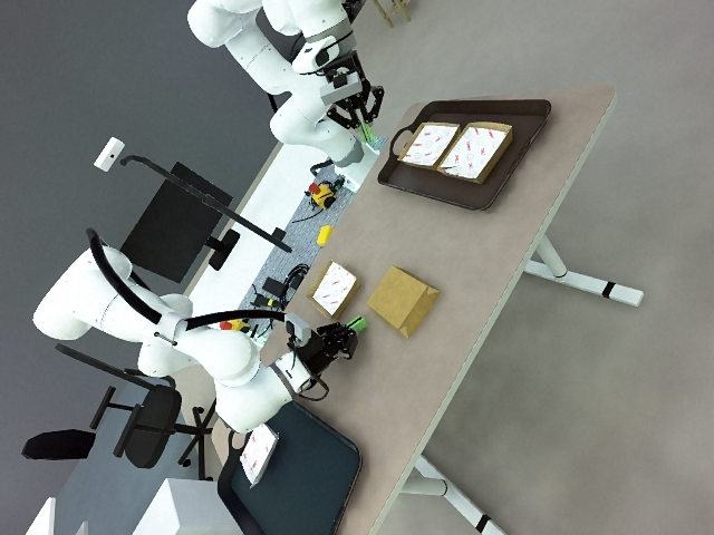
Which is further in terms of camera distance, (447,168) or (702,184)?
(702,184)

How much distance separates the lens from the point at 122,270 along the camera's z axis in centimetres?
83.6

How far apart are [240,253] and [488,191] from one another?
1.410 metres

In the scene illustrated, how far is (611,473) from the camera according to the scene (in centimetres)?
115.2

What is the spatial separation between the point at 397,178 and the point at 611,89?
0.512 metres

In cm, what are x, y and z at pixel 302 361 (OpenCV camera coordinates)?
(-11.2, 19.6, 75.8)

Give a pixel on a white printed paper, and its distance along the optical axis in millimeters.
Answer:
[262, 451], 899 millimeters

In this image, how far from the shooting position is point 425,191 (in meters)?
0.940

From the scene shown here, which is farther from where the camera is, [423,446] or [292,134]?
[292,134]

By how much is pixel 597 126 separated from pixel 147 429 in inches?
94.85

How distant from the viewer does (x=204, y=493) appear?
1.945m

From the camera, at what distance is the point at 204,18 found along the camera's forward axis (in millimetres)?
926

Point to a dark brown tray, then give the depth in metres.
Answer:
[519, 110], 0.842 metres

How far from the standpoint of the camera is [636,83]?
169.5 cm

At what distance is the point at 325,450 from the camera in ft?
2.560

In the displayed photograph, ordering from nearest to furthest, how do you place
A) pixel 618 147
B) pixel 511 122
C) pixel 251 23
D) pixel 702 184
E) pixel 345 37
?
pixel 345 37 < pixel 511 122 < pixel 251 23 < pixel 702 184 < pixel 618 147

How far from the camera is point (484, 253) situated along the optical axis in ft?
2.449

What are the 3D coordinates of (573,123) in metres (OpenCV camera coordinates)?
(0.444, -0.296, 0.747)

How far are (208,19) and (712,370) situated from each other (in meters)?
1.747

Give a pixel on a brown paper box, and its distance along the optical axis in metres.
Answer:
[408, 297], 0.777 metres
